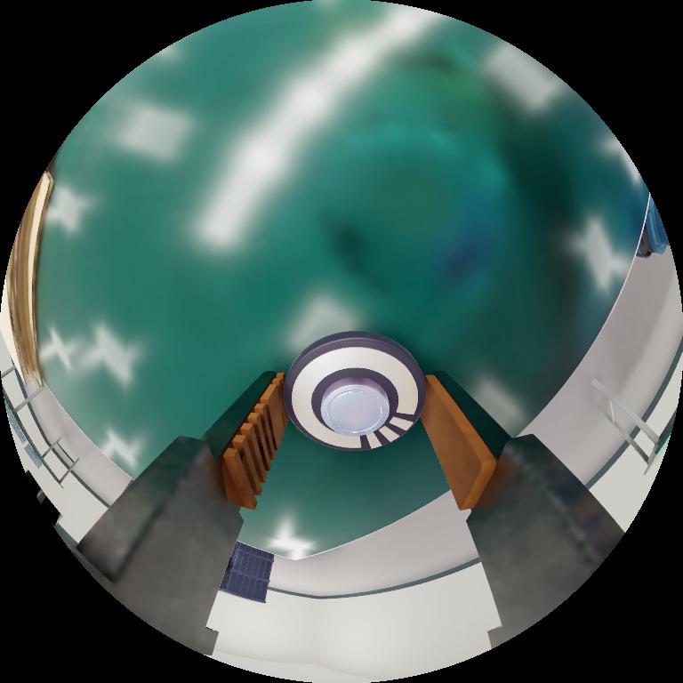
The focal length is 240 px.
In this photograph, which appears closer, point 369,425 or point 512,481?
point 512,481

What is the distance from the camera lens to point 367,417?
0.063 meters

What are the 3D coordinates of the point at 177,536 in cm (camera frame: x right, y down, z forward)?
(-2.1, 2.6, 1.8)

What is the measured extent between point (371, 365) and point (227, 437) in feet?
0.125

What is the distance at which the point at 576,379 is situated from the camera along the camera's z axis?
0.957m

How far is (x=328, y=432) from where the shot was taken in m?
0.070

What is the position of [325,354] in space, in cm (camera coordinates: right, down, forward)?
(-0.4, 0.3, 5.9)

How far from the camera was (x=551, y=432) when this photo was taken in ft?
3.709

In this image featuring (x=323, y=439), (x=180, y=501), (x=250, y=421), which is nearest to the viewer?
(x=180, y=501)

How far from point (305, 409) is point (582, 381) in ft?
6.074

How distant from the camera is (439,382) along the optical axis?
0.200ft

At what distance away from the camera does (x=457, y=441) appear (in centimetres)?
4.1

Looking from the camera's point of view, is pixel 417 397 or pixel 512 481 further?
pixel 417 397

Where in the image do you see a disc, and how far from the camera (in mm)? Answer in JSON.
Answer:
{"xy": [335, 406], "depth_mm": 62}

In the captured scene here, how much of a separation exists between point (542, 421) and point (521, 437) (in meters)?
1.733

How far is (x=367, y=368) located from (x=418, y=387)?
0.016 m

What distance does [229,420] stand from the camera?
1.73 inches

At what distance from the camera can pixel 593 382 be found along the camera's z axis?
947 mm
